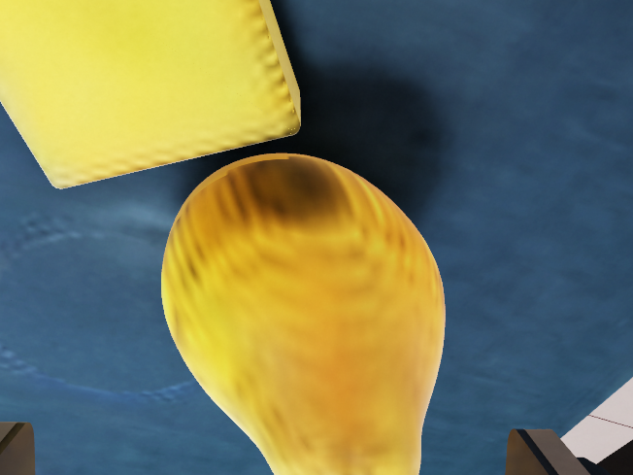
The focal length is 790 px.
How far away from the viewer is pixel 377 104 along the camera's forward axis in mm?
226

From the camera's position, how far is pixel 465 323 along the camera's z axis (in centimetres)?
29.2

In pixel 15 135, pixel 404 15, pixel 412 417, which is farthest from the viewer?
pixel 15 135

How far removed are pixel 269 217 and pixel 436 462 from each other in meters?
0.205

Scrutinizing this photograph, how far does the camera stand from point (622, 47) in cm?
21.5

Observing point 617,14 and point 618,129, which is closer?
point 617,14

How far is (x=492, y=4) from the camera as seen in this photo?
0.675 ft

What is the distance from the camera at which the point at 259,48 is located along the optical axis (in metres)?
0.190

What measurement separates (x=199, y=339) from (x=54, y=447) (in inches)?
7.04

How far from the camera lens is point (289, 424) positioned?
0.176 meters

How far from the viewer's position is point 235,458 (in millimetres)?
351

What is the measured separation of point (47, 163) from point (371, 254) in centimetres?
9.1

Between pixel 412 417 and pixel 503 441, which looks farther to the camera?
pixel 503 441

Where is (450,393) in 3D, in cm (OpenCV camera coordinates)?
(5.4, 6.3, 32.2)

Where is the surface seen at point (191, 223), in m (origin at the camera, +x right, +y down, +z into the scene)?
(-0.033, -0.004, 0.208)

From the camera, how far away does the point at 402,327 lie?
0.611ft

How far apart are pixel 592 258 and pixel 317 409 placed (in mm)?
138
